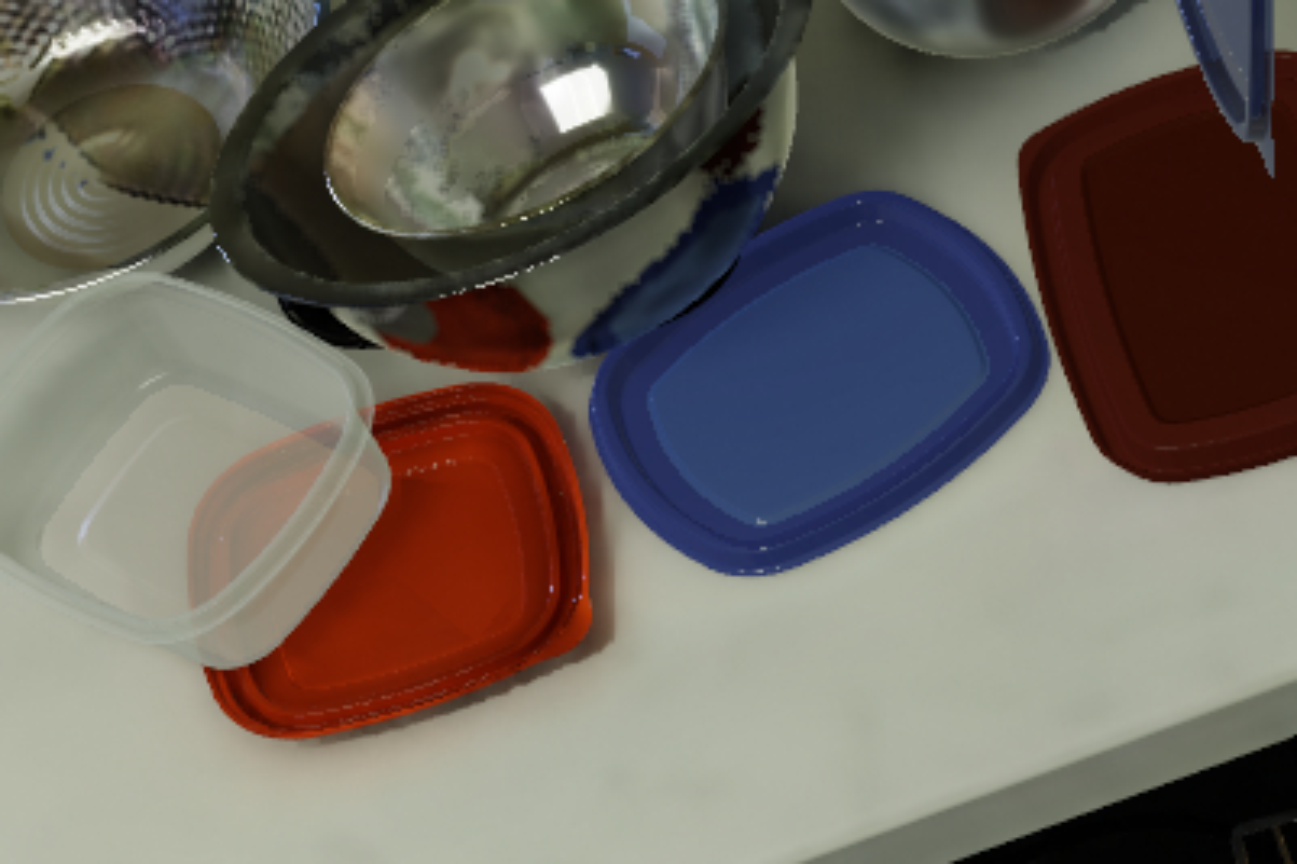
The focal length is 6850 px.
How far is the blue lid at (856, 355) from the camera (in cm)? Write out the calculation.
Physical size: about 19.1 cm
Opposite edges: (646, 523), (990, 249)
Apparent size = sqrt((990 - 646)^2 + (523 - 249)^2) = 440 px
Distance = focal length * physical size / apparent size = 6850 * 19.1 / 440 = 297.4 cm
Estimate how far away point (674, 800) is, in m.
2.836
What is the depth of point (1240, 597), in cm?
280.9
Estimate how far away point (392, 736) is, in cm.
290.3
